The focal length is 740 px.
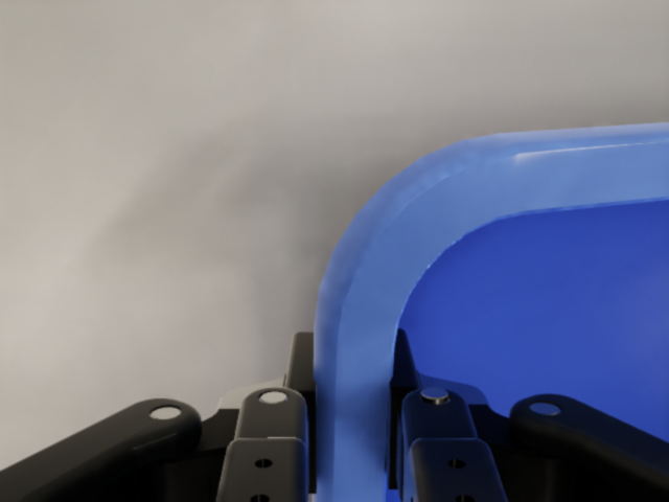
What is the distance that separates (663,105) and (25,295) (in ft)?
0.636

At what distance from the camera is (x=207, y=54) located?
18.0cm

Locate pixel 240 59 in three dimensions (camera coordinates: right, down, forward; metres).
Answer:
(-0.023, -0.047, 0.183)

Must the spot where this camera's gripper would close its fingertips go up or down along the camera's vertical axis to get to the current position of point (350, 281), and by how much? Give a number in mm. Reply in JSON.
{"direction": "up", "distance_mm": 23}

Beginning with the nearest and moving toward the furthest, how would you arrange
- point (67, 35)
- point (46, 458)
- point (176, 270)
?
point (46, 458), point (67, 35), point (176, 270)

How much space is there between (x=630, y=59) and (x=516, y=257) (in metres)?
0.076

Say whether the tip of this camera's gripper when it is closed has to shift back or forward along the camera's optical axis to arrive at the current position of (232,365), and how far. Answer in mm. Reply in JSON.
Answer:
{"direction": "forward", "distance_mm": 30}

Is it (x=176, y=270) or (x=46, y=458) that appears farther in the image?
(x=176, y=270)

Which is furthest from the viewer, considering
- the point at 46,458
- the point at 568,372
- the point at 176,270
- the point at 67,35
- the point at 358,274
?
the point at 568,372

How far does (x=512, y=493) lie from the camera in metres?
0.127

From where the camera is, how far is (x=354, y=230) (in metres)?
0.135

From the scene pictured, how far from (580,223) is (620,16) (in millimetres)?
66

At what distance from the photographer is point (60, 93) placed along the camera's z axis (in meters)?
0.171

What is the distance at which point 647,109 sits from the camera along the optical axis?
0.757ft

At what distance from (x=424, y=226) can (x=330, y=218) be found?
7.4cm

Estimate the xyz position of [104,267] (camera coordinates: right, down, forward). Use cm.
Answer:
(-5.8, 0.4, 18.8)

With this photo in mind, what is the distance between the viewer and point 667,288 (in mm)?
219

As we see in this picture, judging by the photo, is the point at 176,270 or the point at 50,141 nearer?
the point at 50,141

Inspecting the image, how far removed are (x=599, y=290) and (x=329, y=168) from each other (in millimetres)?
84

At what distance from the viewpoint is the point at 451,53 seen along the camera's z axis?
20.2cm

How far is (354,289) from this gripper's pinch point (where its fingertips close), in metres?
0.051

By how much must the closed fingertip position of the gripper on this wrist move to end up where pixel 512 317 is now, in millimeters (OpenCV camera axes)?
(45, -11, 24)

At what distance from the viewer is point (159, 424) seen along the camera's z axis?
0.124m

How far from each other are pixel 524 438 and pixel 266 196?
0.325 feet

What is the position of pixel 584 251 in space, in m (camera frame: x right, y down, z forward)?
(0.068, 0.000, 0.203)

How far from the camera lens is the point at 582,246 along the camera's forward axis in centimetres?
20.2

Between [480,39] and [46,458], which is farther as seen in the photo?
[480,39]
